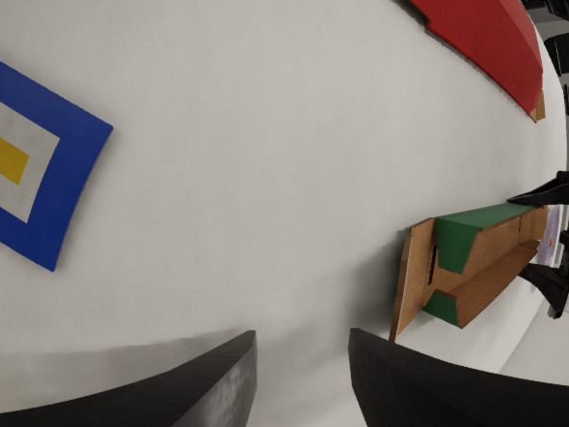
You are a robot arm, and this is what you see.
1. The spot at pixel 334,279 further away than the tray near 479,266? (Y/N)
N
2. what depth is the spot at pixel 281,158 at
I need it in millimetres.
90 millimetres, roughly.
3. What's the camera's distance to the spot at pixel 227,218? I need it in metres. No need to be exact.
About 0.08 metres.
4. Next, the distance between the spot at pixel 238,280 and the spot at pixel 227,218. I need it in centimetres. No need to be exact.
Estimated: 2 centimetres.
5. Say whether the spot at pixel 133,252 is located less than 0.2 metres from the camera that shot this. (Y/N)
Y
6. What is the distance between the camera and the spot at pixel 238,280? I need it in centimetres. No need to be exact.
It's roughly 9 centimetres from the lens.
